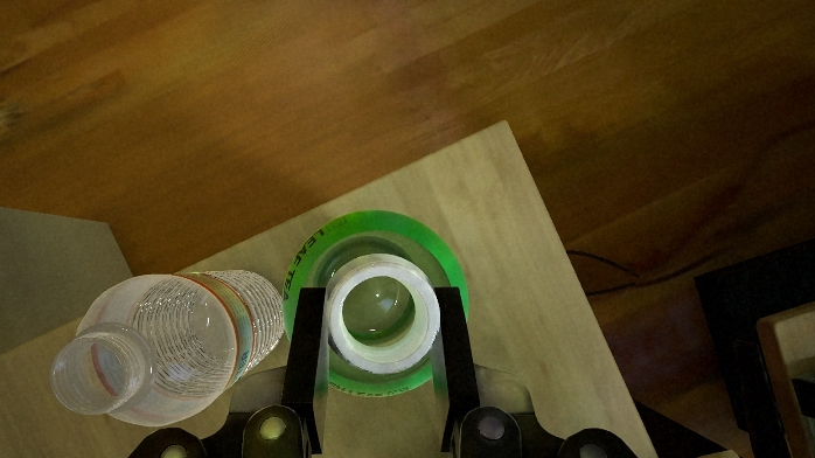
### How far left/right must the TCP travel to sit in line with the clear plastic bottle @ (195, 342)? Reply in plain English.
7.1 centimetres left to line up with the clear plastic bottle @ (195, 342).

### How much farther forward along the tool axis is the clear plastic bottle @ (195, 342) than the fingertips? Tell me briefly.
Estimated 2.9 centimetres.

